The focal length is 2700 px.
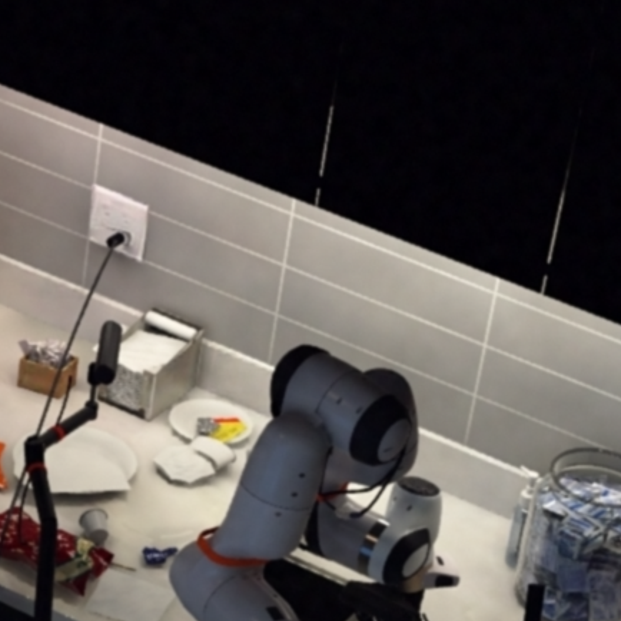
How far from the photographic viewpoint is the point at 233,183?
15.798 ft

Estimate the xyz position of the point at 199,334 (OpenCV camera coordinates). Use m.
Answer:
(-0.202, 0.043, 4.939)

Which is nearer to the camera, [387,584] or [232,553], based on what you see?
[232,553]

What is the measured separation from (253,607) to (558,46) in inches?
37.32

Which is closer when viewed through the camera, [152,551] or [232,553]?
[232,553]

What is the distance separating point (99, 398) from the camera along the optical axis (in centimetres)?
491.9

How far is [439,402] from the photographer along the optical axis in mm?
4770

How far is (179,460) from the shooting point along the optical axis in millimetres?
4729

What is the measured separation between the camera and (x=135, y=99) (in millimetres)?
4421

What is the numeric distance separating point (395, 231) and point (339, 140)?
167mm

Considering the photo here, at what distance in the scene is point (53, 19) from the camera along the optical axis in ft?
14.575

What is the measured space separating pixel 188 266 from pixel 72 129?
0.329 m

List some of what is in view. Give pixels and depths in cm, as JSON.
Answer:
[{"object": "white napkin", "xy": [148, 598], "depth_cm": 440.8}, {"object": "white plate", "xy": [188, 424], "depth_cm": 489.0}]

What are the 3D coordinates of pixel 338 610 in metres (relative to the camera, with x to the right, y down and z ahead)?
(0.051, 0.548, 4.942)

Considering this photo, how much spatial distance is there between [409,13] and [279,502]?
0.831 m

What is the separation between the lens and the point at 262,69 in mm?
4274

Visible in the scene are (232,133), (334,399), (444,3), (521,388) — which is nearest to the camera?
(334,399)

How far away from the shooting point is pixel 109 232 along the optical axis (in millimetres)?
4991
